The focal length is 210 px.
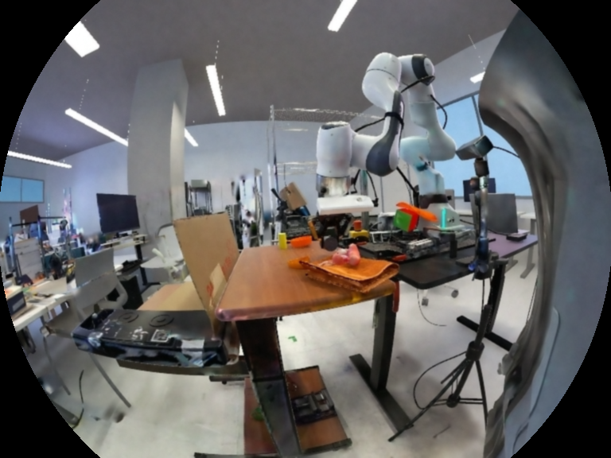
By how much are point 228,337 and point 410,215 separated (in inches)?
27.01

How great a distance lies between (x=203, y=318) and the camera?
16.85 inches

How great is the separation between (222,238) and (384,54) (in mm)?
803

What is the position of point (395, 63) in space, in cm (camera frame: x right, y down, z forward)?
(27.0, -49.5, 45.6)

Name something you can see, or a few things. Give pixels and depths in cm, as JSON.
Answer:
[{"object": "pink plush toy", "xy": [348, 254], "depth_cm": 45.5}, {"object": "grey chair", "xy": [97, 272], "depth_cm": 68.7}, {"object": "orange towel", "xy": [368, 267], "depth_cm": 44.6}, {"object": "long black box", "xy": [157, 346], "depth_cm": 29.7}]

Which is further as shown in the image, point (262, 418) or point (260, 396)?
point (262, 418)

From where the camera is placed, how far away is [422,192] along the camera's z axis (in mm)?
739

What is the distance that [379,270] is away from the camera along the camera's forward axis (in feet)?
1.34

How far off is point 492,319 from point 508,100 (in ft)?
4.63

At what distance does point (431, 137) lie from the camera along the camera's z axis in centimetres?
66.3

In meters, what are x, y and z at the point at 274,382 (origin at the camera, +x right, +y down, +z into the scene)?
(-0.070, 0.351, 0.394)

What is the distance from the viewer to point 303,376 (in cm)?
90.8

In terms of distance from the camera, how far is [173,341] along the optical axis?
323mm

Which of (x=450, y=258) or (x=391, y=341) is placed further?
(x=391, y=341)

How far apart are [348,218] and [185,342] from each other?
508 mm

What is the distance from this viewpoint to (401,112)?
46.6cm

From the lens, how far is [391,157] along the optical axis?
17.85 inches

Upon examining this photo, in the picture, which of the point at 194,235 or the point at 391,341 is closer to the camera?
the point at 194,235
